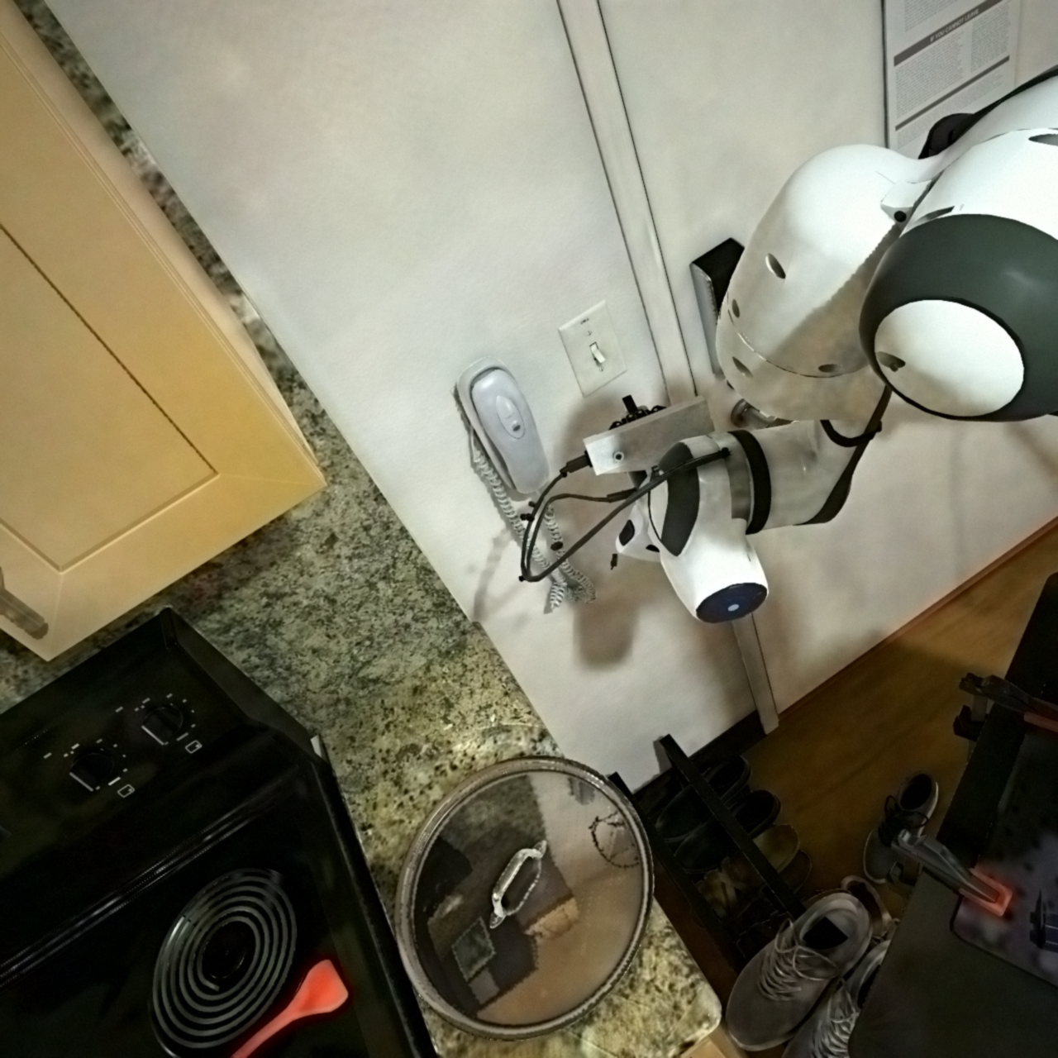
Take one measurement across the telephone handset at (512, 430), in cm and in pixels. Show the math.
Physical size ≈ 5.7 cm
Opposite edges: (491, 439), (534, 421)
Size in the image = √((534 − 491)² + (439 − 421)²) = 47 px
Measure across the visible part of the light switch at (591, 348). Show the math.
Physical size ≈ 7.2 cm
Opposite edges: (568, 358), (618, 339)
Size in the image = √((618 − 568)² + (358 − 339)²) = 53 px
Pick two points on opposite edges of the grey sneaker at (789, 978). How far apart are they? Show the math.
Physical size ≈ 30.2 cm
Opposite edges: (735, 1042), (866, 888)
Size in the image = √((866 − 735)² + (1042 − 888)²) = 202 px
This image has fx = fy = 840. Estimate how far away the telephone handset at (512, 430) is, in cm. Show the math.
Distance from the camera = focal length × physical size / size in the image = 840 × 5.7 / 47 = 101.9 cm
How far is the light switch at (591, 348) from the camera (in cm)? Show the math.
Distance from the camera = focal length × physical size / size in the image = 840 × 7.2 / 53 = 114.1 cm
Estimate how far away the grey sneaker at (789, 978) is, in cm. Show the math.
Distance from the camera = focal length × physical size / size in the image = 840 × 30.2 / 202 = 125.6 cm
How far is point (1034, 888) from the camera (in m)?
0.788
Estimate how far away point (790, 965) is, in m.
1.253
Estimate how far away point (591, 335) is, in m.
1.062
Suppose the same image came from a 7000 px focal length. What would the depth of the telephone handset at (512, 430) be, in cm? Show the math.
Distance from the camera = focal length × physical size / size in the image = 7000 × 5.7 / 47 = 848.9 cm
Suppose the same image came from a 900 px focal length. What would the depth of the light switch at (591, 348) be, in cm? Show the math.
Distance from the camera = focal length × physical size / size in the image = 900 × 7.2 / 53 = 122.3 cm
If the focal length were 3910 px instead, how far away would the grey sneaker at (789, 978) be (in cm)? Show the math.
Distance from the camera = focal length × physical size / size in the image = 3910 × 30.2 / 202 = 584.6 cm
